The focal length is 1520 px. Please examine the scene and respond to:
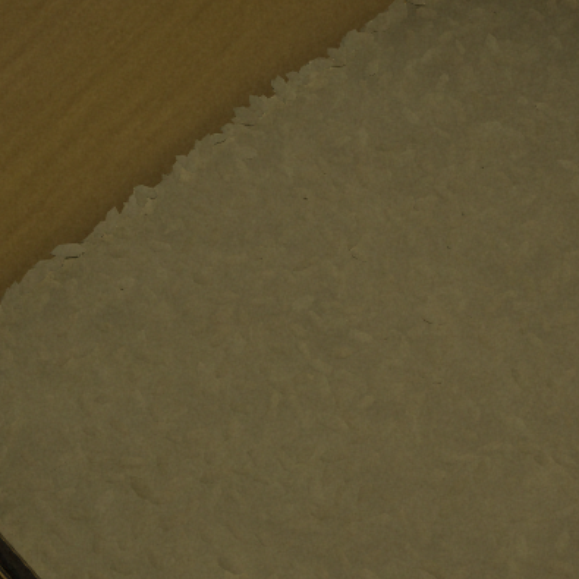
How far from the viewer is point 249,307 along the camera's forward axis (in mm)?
260

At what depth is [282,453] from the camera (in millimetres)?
247

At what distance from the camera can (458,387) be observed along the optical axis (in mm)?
254

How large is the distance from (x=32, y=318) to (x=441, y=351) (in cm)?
6.9

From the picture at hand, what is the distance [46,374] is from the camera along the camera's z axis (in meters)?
0.25

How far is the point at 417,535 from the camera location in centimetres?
24.2

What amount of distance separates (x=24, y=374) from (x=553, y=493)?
8.8cm

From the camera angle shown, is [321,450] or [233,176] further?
[233,176]

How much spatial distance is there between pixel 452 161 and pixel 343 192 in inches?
0.82

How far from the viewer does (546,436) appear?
0.25 metres

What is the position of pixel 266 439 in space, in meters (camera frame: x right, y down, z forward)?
(-0.004, 0.024, 0.248)

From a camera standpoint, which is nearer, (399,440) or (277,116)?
(399,440)

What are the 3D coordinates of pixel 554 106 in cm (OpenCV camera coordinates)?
(4.9, -3.4, 27.9)

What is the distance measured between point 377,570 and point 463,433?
28 millimetres

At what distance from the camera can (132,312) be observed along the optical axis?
25.8 cm

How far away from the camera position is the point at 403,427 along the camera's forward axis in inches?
9.89

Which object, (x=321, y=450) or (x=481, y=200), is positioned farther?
(x=481, y=200)

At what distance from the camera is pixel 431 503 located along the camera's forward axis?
0.804 ft

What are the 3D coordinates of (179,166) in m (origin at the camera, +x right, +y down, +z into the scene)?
(-0.019, -0.022, 0.270)

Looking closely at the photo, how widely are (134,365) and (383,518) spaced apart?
0.157 feet
